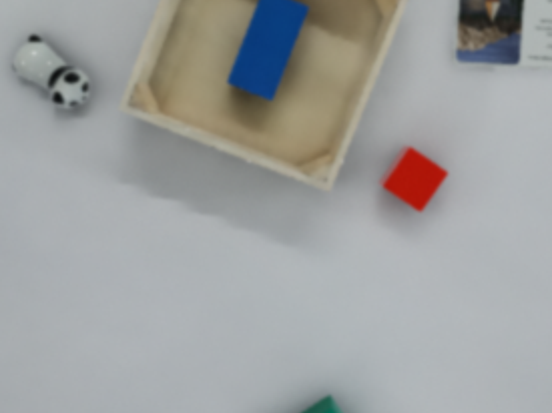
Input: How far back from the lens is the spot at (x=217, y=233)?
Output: roughly 661 mm
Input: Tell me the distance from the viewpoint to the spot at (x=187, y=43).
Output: roughly 644 mm
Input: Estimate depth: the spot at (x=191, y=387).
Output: roughly 671 mm
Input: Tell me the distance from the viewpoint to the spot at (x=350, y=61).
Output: roughly 645 mm
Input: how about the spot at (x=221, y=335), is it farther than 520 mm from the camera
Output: yes
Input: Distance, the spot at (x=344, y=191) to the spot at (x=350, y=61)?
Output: roughly 82 mm
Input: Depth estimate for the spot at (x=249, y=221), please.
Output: roughly 660 mm
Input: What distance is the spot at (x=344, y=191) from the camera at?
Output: roughly 659 mm
